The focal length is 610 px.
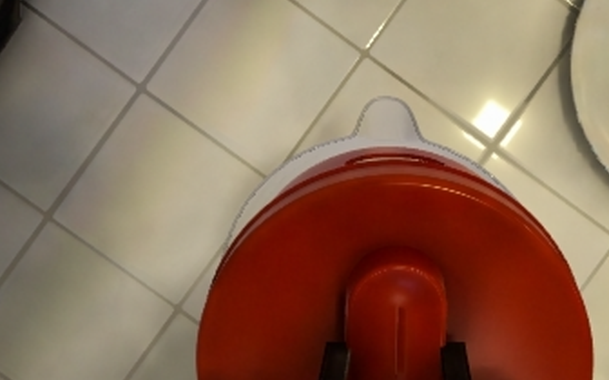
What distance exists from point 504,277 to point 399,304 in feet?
0.107

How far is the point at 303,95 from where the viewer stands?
1.401 ft

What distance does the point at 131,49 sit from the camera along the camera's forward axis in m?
0.444

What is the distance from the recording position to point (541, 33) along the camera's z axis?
0.397 meters

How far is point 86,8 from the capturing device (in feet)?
1.464

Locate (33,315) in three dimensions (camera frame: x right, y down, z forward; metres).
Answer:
(-0.184, 0.087, 0.472)

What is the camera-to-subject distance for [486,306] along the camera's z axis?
174 millimetres

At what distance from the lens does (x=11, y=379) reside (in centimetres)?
47.8

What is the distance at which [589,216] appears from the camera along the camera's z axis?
15.84 inches

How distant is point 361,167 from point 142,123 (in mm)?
296

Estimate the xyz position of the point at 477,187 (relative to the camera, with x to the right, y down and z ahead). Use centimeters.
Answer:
(5.2, -0.1, 17.2)

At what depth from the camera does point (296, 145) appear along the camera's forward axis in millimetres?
431

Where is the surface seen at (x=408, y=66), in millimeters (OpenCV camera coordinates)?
(75, -87, 413)

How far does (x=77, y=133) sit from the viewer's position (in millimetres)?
455
